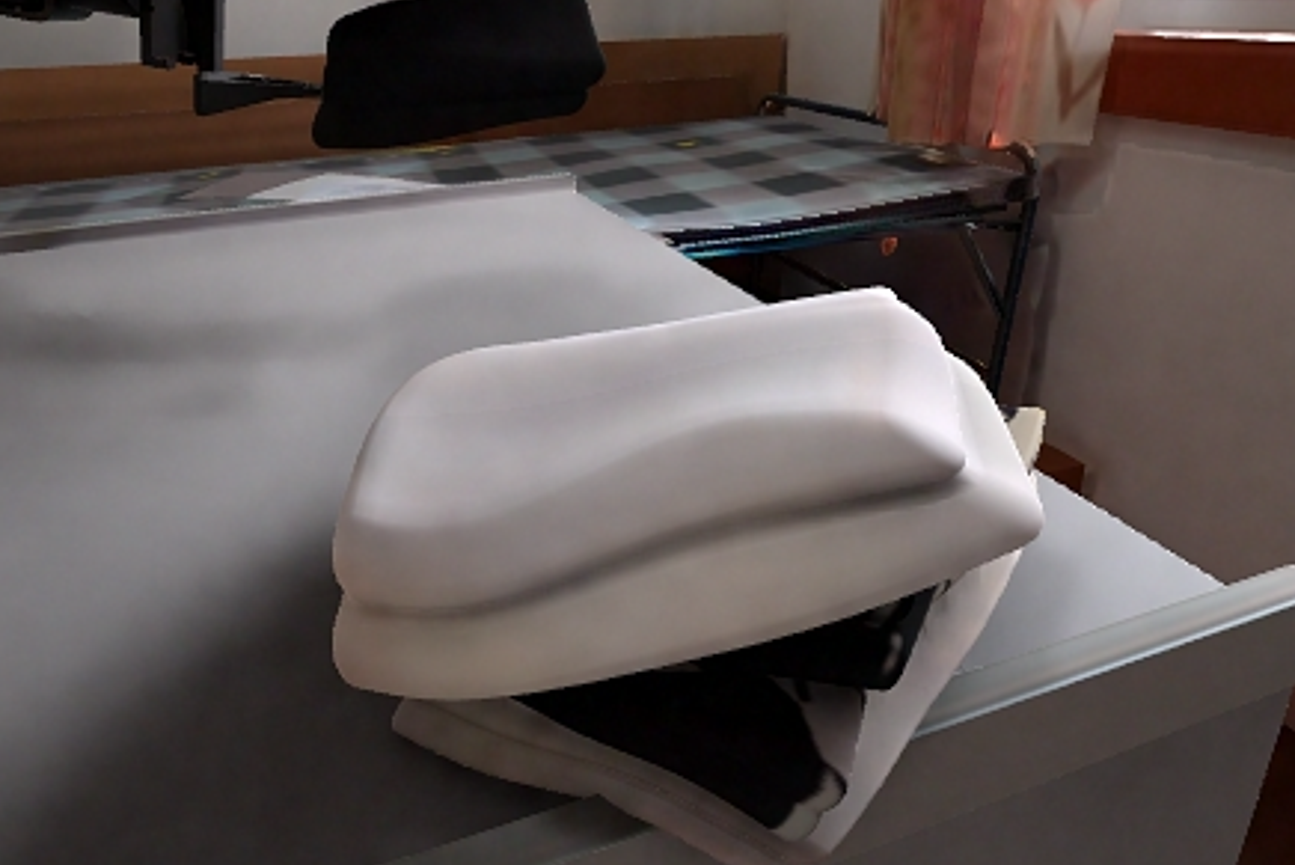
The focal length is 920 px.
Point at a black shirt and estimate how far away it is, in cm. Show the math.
Pixel: (408, 69)
Edges: (324, 68), (590, 17)
Span in the image = √((590 − 324)² + (68 − 17)²) = 271 px
Physical span ≈ 14.1 cm
Depth = focal length × physical span ÷ span in the image = 920 × 14.1 ÷ 271 = 47.9 cm
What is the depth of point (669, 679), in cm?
21.8
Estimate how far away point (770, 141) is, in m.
1.722
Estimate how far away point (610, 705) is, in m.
0.220
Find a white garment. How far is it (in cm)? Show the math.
Pixel: (839, 399)
Edges: (332, 547), (1012, 442)
Span in the image = √((1012 − 332)² + (547 − 442)²) = 688 px
Physical span ≈ 16.3 cm
Depth = focal length × physical span ÷ span in the image = 920 × 16.3 ÷ 688 = 21.8 cm
